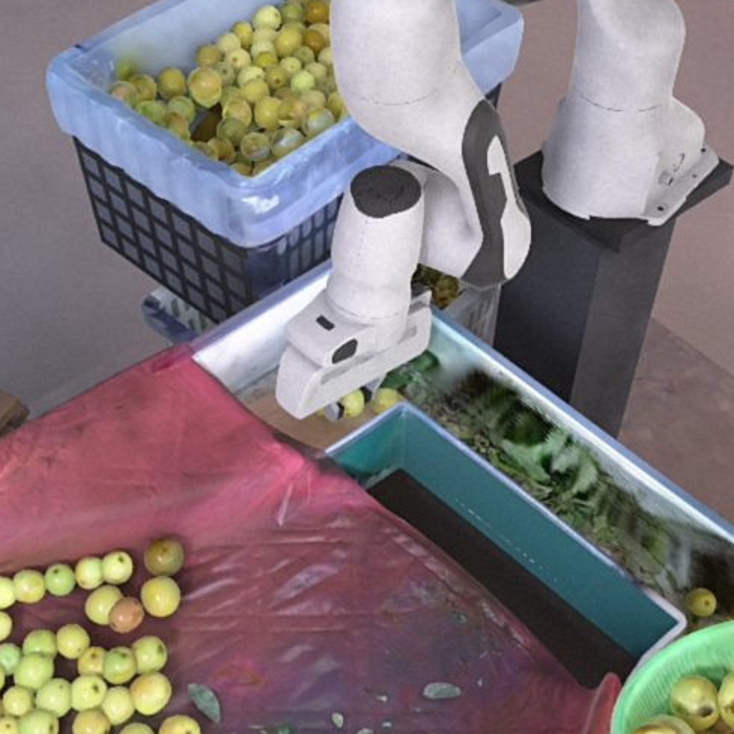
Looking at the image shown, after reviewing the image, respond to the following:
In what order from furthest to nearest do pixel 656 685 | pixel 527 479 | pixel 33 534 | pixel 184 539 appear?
pixel 527 479
pixel 184 539
pixel 33 534
pixel 656 685

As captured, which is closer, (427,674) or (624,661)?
(427,674)

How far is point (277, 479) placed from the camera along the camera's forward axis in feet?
4.000

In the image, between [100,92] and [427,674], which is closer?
[427,674]

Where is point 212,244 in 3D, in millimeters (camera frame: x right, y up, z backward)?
(-193, 154, -1493)

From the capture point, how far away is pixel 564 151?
4.441ft

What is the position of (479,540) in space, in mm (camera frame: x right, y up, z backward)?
(127, -198, -1367)

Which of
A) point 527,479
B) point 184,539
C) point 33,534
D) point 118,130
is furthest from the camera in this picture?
point 118,130

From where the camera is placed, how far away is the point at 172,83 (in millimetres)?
1631

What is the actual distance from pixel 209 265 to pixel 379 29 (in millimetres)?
654

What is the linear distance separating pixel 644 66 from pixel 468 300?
512 millimetres

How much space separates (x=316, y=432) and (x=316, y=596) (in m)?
0.218

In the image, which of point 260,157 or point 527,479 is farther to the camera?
point 260,157

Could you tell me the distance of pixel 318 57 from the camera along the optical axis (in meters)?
1.681

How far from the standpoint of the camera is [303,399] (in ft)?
4.013

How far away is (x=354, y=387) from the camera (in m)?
1.287

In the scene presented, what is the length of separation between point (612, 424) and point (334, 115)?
0.589 metres

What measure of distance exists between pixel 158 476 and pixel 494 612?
36.6 centimetres

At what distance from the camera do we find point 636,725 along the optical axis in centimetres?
105.0

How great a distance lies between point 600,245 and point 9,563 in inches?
28.70

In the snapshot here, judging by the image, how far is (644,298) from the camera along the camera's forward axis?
152.2 cm

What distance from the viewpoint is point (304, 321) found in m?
1.214

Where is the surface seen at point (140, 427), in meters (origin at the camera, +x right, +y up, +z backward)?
(-0.233, -0.063, -1.228)
